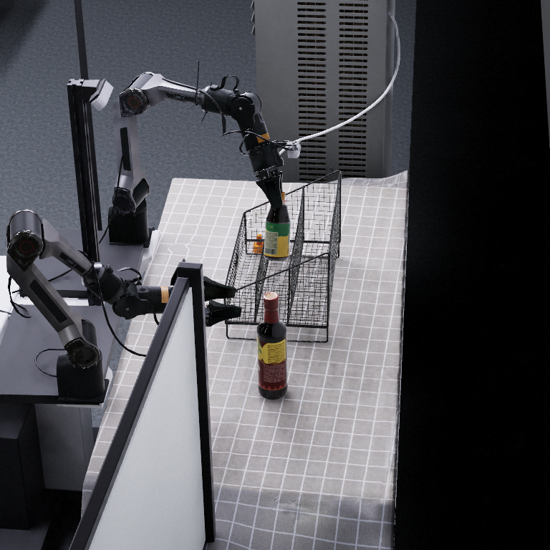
<question>Along the viewing direction, how far away is the black wire rack located at (296,255)?
[1] 650 centimeters [2] 357 centimeters</question>
<answer>2</answer>
<question>Find the distance between the dark seasoning bottle located at (271,380) and the camera.
[1] 609 centimeters [2] 328 centimeters [3] 1132 centimeters [4] 176 centimeters</question>
<answer>2</answer>
<question>Where along the depth axis is the surface at (367,63), counting from the camera?
[1] 89 centimeters [2] 400 centimeters [3] 188 centimeters</question>
<answer>2</answer>
<question>What's the depth to the surface at (374,7)?
[1] 392 centimeters [2] 195 centimeters</question>
<answer>1</answer>
<question>The surface at (129,363) — depth?
[1] 343 centimeters [2] 504 centimeters</question>
<answer>1</answer>
<question>Say the depth of the surface at (51,283).
[1] 363 centimeters [2] 184 centimeters [3] 47 centimeters [4] 93 centimeters</question>
<answer>1</answer>
<question>how far between the dark seasoning bottle located at (271,380) and the black wire rack located at (296,255)
[1] 85 centimeters [2] 181 centimeters [3] 19 centimeters [4] 40 centimeters</question>
<answer>4</answer>
